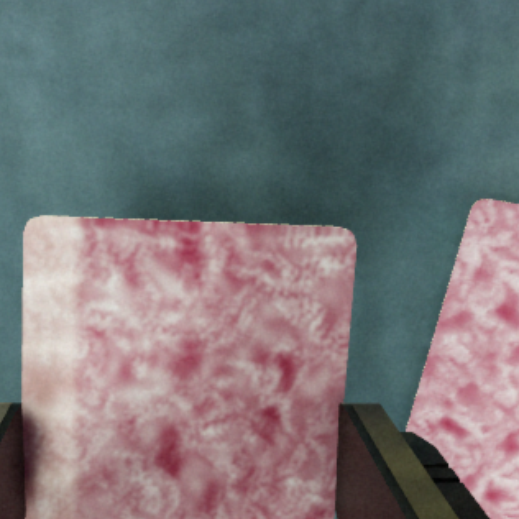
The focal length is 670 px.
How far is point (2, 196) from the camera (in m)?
0.172
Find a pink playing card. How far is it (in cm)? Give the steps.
Pixel: (237, 427)
Endpoints: (21, 406), (338, 410)
Span in the image = √((338 - 21)² + (410 - 406)²) = 317 px
Physical span ≈ 5.6 cm
Distance = focal length · physical span / span in the image = 670 · 5.6 / 317 = 11.8 cm
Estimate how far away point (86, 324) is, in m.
0.116
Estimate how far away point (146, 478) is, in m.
0.121
